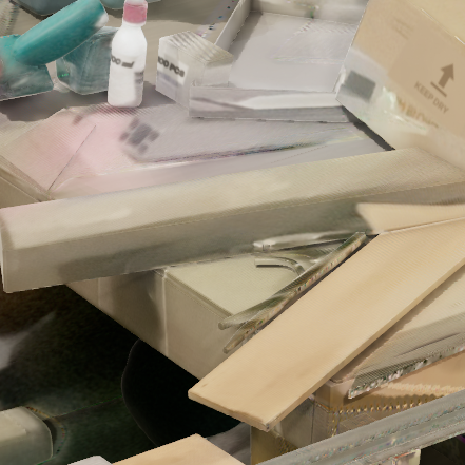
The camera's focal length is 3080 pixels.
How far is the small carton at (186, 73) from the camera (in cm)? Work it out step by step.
True size: about 9.2 cm
Endpoints: (172, 99), (205, 40)
Apparent size = sqrt((205 - 172)^2 + (99 - 40)^2) = 68 px
Depth = focal length * true size / apparent size = 3080 * 9.2 / 68 = 416.7 cm
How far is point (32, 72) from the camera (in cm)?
408.2
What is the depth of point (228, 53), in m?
4.127
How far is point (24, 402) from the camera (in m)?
4.655
